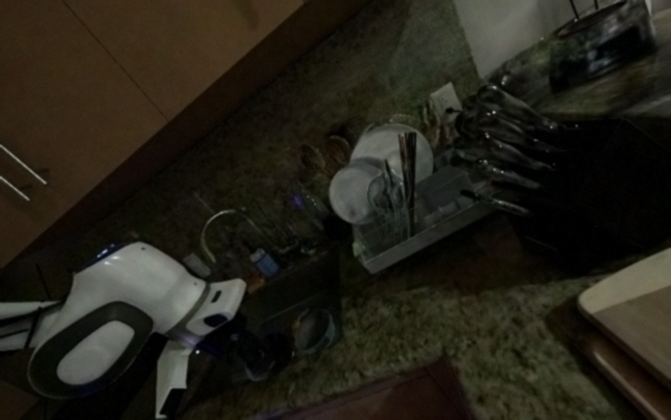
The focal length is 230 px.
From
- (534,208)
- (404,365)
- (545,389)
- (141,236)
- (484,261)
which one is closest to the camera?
(545,389)

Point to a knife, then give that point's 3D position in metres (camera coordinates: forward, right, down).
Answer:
(496,130), at (0.297, 0.206, -0.101)

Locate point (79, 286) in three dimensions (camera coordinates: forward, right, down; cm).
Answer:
(28.1, -31.1, 9.2)

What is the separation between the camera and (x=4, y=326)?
0.290 metres

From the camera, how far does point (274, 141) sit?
0.847 m

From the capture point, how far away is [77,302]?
0.908ft

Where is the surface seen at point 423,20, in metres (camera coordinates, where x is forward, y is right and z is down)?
(0.696, 0.263, -0.569)

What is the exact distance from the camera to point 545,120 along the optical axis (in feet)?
1.011

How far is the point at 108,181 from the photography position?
635mm

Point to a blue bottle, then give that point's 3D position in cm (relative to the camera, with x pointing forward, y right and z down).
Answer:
[263,264], at (96.4, -29.9, 22.5)

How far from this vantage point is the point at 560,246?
0.343 meters

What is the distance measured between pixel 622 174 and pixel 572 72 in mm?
501

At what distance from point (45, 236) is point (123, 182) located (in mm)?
289

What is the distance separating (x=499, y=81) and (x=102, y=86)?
109.3 centimetres

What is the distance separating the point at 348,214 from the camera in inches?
30.31

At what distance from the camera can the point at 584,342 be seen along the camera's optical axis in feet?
0.933

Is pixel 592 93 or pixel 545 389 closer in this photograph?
pixel 545 389

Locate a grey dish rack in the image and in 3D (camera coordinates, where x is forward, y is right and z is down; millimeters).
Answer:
(369,245), at (521, 77, 79)

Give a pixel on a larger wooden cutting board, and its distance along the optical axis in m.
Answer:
(653, 396), 0.228 m

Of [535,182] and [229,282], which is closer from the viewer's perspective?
[535,182]

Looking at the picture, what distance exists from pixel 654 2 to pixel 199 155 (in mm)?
1525
